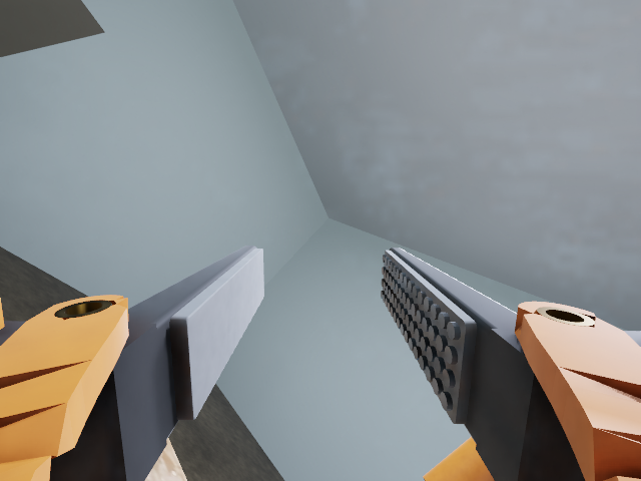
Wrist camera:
Is it more than 3 centimetres from the camera to pixel column 19, row 475?
Answer: No.
Distance between pixel column 398, row 267 and pixel column 450, row 473 please
Answer: 28.0 centimetres.
I need to know which of pixel column 398, row 267 and pixel column 537, row 393 is farther from the camera.
Answer: Pixel column 398, row 267.
What's the range from the camera to pixel column 16, row 459?
Answer: 1.8 centimetres.
What's the z-distance of pixel column 261, row 289 from the camera?
Answer: 10.7 centimetres.
How far into the scene is pixel column 245, row 264, counting from the camera?
Answer: 8.5 centimetres.
What's the depth to pixel column 450, row 473?
Answer: 25.6 centimetres.
